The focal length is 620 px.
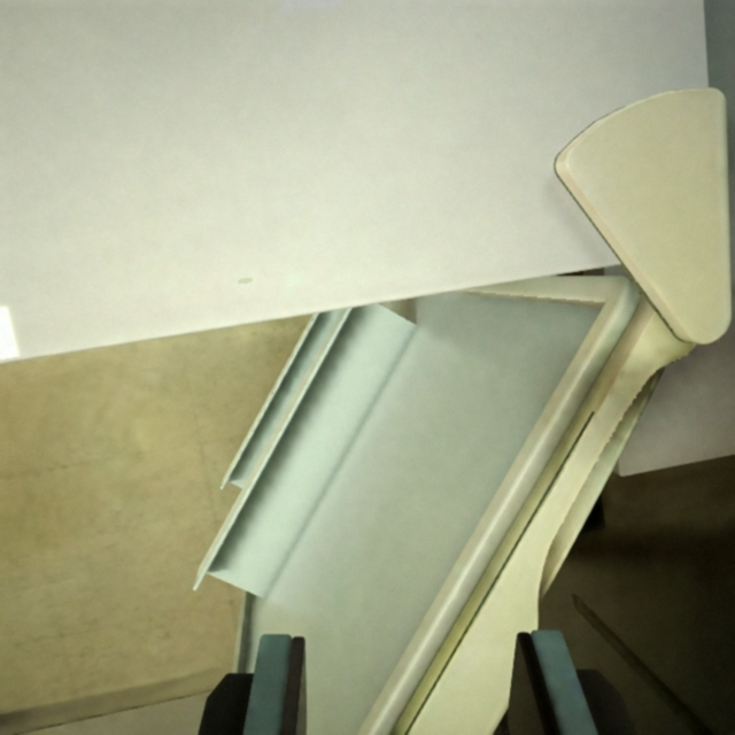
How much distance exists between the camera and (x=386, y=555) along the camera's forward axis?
0.44 m

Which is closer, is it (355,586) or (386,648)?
(386,648)

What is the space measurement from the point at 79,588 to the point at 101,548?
8.4 cm

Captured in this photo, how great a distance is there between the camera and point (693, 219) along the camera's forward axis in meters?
0.27

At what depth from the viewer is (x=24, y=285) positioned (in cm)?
24.3

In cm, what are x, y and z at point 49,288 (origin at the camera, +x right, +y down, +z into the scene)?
(-12.5, -3.1, 24.4)

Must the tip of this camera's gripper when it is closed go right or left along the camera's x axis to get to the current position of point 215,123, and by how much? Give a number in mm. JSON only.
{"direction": "left", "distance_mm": 67}

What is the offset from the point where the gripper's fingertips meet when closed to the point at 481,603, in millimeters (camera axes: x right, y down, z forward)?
(47, 61, 189)

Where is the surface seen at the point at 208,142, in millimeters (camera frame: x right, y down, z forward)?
(-63, -89, 245)

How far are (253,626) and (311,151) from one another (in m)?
0.59

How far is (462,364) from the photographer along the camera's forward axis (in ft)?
1.60

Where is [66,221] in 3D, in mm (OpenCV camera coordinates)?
(-118, -57, 242)

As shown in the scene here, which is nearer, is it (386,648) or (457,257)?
(457,257)

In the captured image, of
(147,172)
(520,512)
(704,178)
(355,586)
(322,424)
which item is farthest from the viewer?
(322,424)

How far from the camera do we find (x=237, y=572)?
70.4 centimetres

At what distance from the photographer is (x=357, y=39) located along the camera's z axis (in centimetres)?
24.8

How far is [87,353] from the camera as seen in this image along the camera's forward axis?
1.05 metres

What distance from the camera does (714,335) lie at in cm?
27.6

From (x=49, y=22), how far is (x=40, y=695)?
4.082 ft

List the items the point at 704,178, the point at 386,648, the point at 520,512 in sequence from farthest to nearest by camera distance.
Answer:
the point at 386,648 → the point at 520,512 → the point at 704,178

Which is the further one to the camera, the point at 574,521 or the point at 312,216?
the point at 574,521

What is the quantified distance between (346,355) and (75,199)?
1.500ft

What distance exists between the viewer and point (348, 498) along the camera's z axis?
23.46 inches

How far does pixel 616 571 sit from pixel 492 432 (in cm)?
103.9

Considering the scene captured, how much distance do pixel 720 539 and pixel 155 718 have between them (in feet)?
3.77

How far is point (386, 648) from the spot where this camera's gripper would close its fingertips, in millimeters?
283

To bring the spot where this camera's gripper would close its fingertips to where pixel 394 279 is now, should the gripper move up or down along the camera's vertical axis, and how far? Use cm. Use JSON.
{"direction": "up", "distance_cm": 8.8}
